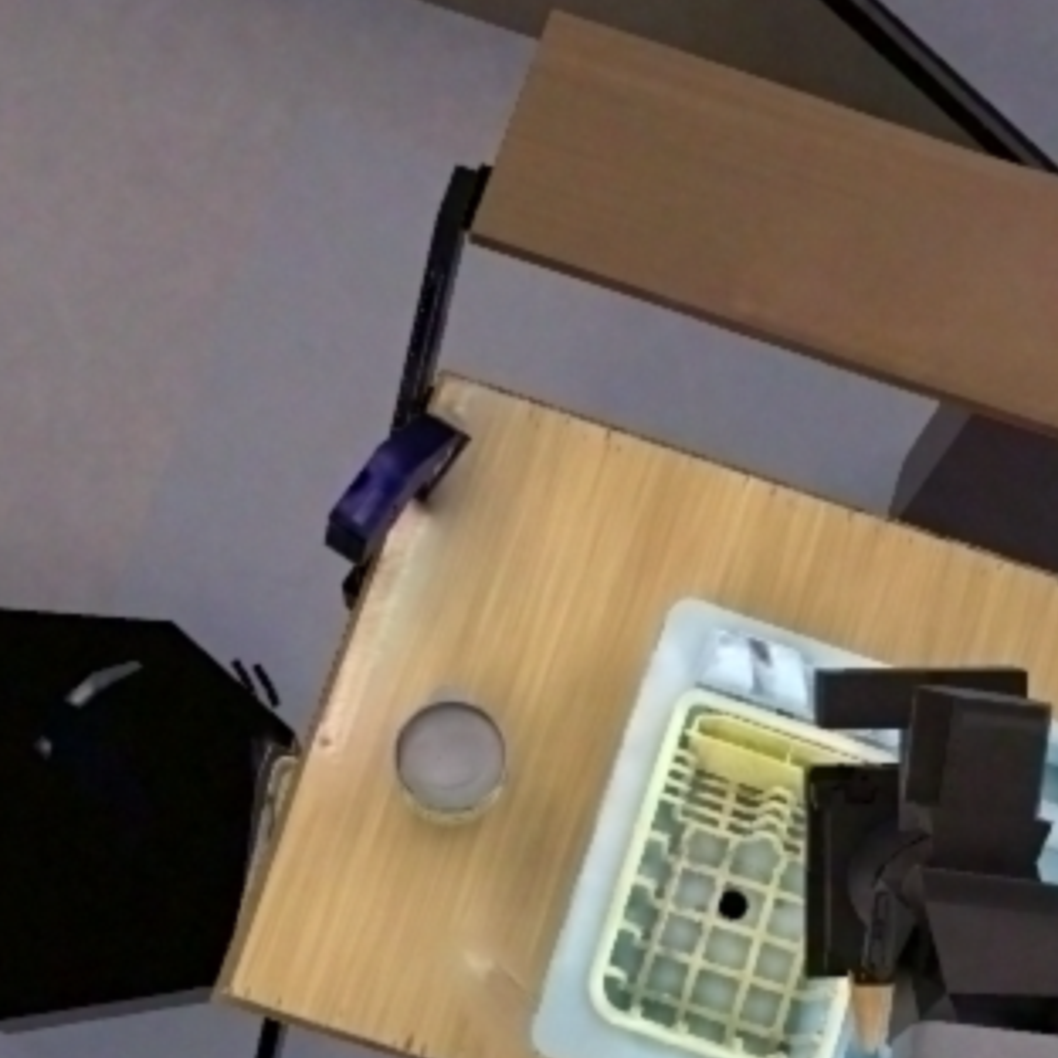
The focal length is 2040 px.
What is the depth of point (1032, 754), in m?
0.806
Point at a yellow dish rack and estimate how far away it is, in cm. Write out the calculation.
Location: (754, 768)
Endpoints: (698, 1054), (803, 722)
Span in pixels = √((803 - 698)² + (1054 - 722)²) = 348 px
Actual span ≈ 18.6 cm
Distance from the camera = focal length · actual span / span in pixels = 2040 · 18.6 / 348 = 109.0 cm
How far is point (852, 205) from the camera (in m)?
1.191
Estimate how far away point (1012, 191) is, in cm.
120.2
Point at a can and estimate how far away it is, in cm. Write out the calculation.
Location: (449, 788)
Endpoints: (407, 803), (495, 715)
Span in pixels = √((495 - 407)² + (803 - 715)²) = 124 px
Actual span ≈ 6.8 cm
Distance from the camera = focal length · actual span / span in pixels = 2040 · 6.8 / 124 = 111.9 cm
